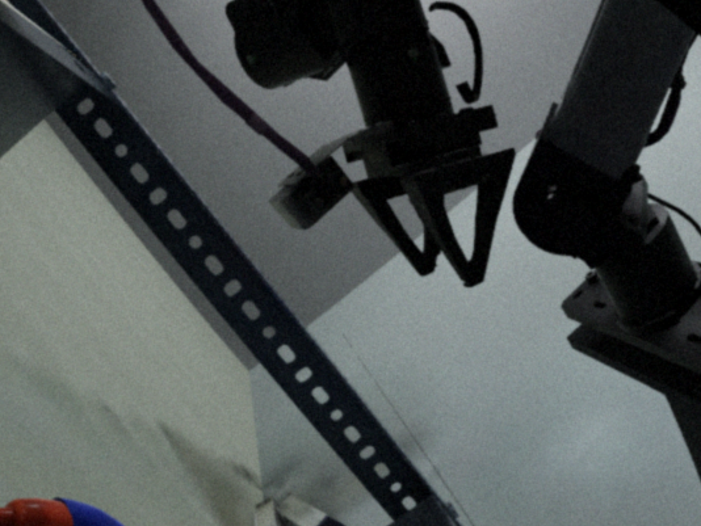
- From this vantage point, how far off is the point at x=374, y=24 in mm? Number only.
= 342
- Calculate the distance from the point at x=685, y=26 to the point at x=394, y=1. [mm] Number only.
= 168
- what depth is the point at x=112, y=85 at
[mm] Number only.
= 342
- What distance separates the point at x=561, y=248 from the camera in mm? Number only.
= 352
